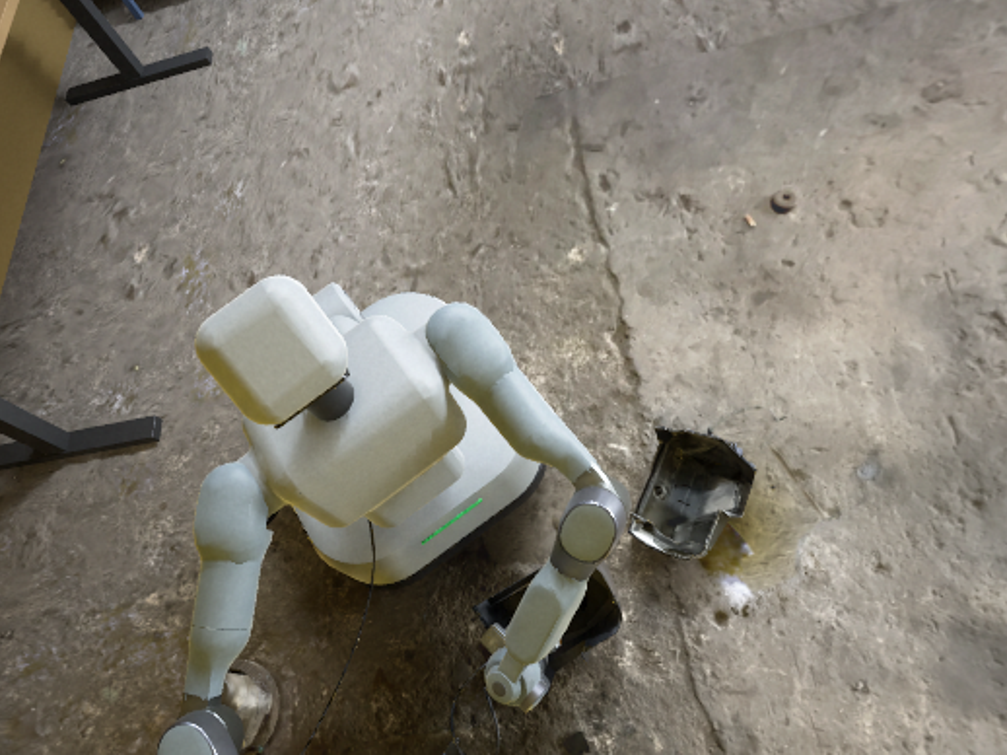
Question: Is the breadth of the dark grey open casing smaller than 0.3 meters? True or false?
Answer: True.

Question: Give me the depth of the dark grey open casing. Use m.
Answer: Maybe 1.66 meters.

